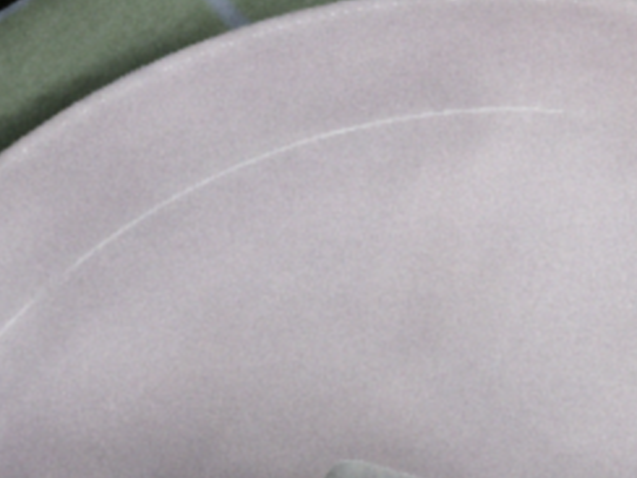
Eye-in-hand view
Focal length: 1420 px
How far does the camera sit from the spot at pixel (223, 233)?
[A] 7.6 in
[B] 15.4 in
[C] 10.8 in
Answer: [A]
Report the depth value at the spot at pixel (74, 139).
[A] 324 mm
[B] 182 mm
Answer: [B]
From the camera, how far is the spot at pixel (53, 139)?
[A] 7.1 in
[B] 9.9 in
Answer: [A]
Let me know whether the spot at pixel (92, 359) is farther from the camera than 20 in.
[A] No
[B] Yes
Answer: [A]
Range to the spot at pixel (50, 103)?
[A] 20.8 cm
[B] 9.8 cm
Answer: [A]
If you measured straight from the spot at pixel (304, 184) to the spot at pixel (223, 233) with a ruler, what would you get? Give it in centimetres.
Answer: 1.3 cm
